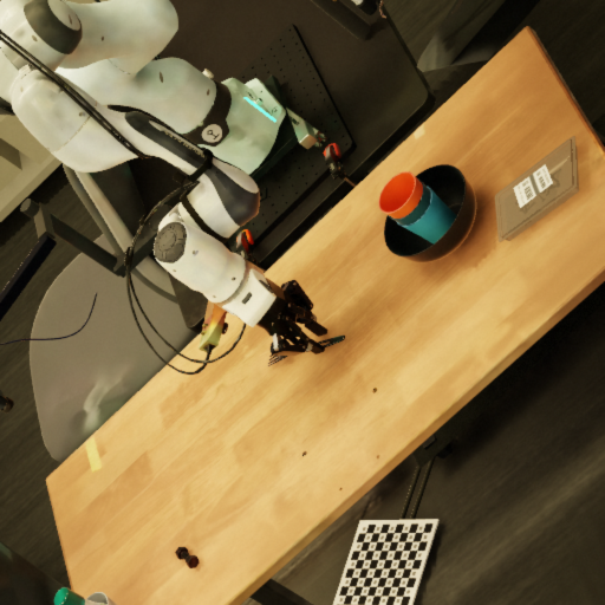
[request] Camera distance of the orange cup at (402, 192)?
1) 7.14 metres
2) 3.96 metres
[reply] 2
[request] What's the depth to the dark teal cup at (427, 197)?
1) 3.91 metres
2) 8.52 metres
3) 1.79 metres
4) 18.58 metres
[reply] 1
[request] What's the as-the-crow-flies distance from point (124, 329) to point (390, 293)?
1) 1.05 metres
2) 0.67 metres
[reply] 1
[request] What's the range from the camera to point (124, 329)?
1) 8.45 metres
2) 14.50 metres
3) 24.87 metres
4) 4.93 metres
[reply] 4
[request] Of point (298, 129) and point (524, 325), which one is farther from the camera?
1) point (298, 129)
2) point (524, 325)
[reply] 1
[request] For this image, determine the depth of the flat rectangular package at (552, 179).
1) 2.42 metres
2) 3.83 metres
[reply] 2
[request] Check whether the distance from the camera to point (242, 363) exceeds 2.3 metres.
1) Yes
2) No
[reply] 1
